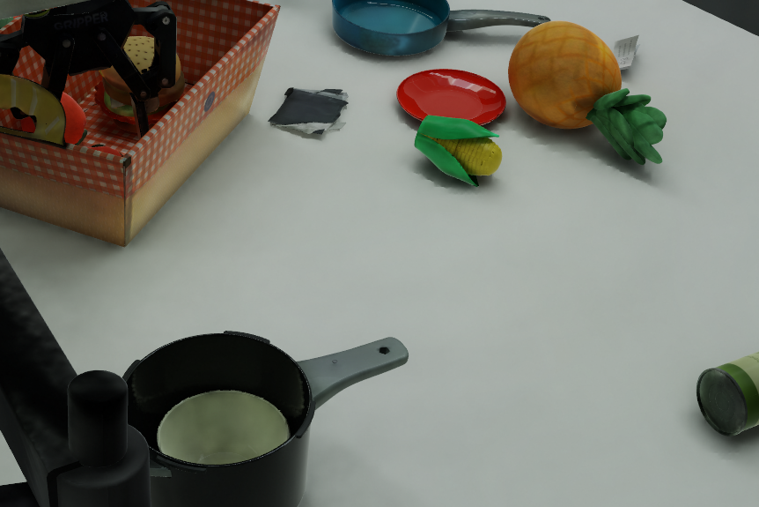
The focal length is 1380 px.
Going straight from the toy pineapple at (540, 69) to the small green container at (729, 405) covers 15.3 in.
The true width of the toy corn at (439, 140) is 1.8 in.
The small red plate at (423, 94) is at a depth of 49.0 in.
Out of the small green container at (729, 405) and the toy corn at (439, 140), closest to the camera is the small green container.
